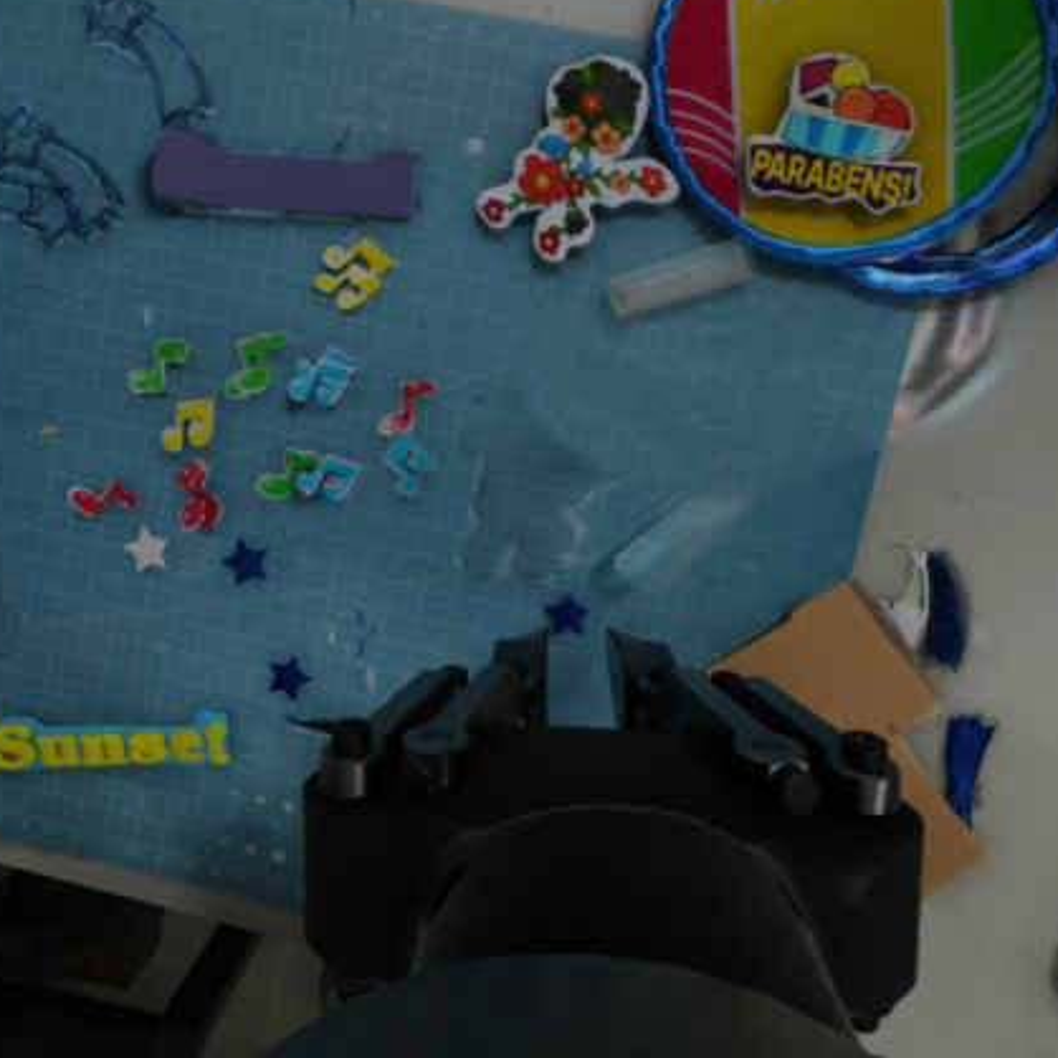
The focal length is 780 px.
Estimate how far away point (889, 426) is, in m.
0.241
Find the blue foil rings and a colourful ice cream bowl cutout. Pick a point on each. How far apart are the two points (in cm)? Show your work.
Blue foil rings: pixel (927, 287), depth ≈ 23.0 cm
Colourful ice cream bowl cutout: pixel (806, 168), depth ≈ 22.4 cm
Difference across the image ≈ 5.1 cm
Depth difference = 23.0 - 22.4 = 0.6 cm
Distance = √(difference across the image² + depth difference²) = √(5.1² + 0.6²) = 5.1 cm
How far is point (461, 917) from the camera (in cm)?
8.3
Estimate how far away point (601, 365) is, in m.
0.244
